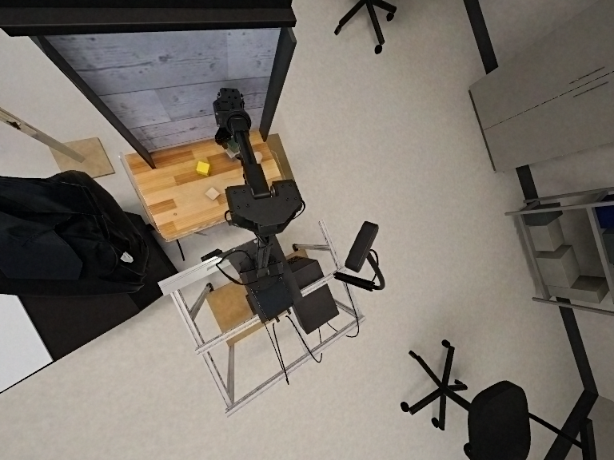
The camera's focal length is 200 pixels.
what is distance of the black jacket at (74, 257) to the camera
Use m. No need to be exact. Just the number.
0.47

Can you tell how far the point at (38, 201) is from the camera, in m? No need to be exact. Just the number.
0.46

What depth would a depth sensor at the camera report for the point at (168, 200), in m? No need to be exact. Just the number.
0.57

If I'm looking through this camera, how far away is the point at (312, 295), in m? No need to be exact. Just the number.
0.78

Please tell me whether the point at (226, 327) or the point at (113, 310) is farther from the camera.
point at (226, 327)

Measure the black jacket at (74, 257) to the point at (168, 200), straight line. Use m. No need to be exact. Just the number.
0.24

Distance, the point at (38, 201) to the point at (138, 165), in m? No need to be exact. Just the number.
0.21

